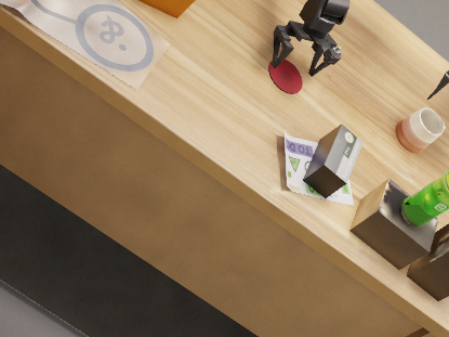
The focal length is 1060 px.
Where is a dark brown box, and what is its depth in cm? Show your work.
Pixel: (405, 245)
Edge pixels: (362, 198), (427, 253)
Size in the image = √((427 − 362)² + (253 − 198)²) = 85 px
True size ≈ 18.6 cm
Distance from the camera = focal length × true size / size in the image = 1060 × 18.6 / 85 = 232.0 cm
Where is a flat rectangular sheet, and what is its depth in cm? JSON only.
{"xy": [51, 8], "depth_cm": 198.3}
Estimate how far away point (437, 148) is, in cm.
254.1
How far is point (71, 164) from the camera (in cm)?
222.5
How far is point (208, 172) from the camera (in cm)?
208.5
